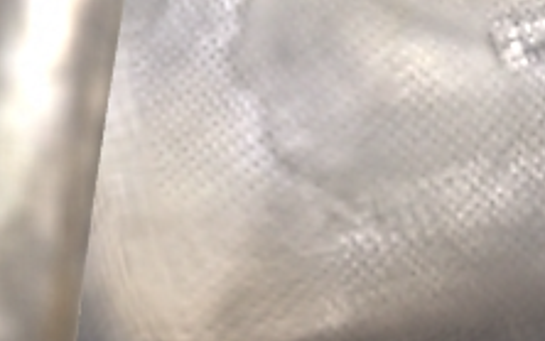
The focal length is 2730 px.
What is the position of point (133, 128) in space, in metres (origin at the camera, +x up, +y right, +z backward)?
(0.009, -0.032, -0.620)

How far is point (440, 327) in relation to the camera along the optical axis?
0.621 m

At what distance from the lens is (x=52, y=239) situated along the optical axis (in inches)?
12.52

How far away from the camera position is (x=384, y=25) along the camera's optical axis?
0.628 m

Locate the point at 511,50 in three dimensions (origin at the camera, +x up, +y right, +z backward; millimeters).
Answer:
(28, 55, -631)

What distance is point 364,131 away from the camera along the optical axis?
0.625 metres

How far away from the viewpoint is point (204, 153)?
2.039 feet

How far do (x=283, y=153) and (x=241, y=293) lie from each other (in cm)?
3.3

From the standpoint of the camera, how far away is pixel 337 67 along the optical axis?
2.055 ft

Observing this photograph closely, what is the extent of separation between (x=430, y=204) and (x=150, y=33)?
75 mm

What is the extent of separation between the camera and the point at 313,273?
0.621m

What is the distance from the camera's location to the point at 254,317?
0.619 m

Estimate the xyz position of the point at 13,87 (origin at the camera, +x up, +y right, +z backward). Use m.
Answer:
(0.010, -0.030, -0.310)

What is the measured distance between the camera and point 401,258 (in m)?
0.622
